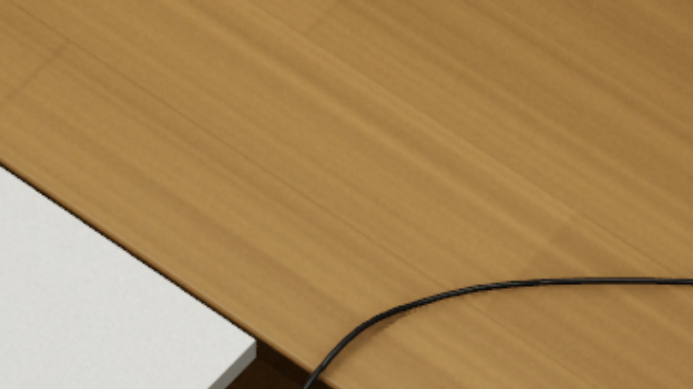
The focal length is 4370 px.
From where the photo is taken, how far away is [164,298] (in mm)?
2396

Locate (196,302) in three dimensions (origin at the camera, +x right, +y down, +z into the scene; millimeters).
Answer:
(-82, 59, 2395)

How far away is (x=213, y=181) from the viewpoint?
96.18 inches

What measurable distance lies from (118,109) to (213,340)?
6.56 inches

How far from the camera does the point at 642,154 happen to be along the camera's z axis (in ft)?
8.061

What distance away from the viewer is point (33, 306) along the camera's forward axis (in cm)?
239.2

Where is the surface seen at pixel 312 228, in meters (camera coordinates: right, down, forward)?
(-0.019, 0.019, 2.425)

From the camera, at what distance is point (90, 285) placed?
2.401m

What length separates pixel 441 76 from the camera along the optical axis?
2.487m

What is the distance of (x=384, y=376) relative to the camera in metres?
2.368

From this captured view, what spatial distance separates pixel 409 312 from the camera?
7.851 feet

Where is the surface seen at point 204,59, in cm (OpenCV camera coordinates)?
(-8.1, -7.7, 249.2)

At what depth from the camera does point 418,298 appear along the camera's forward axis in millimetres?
2398
